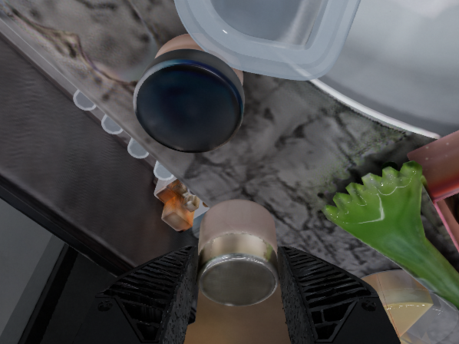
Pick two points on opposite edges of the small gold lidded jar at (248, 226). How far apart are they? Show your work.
True span ≈ 3.4 cm
Endpoints: (200, 226), (275, 227)
Span in the image = sqrt((275 - 200)^2 + (227 - 226)^2) = 75 px
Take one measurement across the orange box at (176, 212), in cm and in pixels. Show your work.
True span ≈ 6.0 cm
Endpoints: (166, 202), (191, 227)
Span in the image = sqrt((191 - 166)^2 + (227 - 202)^2) = 35 px
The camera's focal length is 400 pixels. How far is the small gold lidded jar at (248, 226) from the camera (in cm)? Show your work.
Depth = focal length * true span / span in the image = 400 * 3.4 / 75 = 18.1 cm
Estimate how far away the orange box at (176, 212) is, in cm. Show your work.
Depth = focal length * true span / span in the image = 400 * 6.0 / 35 = 68.6 cm
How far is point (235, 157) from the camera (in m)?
0.226
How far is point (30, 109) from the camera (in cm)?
56.5
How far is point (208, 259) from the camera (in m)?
0.163
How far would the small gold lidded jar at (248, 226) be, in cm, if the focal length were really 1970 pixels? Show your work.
Depth = focal length * true span / span in the image = 1970 * 3.4 / 75 = 89.3 cm
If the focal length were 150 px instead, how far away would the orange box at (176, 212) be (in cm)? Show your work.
Depth = focal length * true span / span in the image = 150 * 6.0 / 35 = 25.7 cm
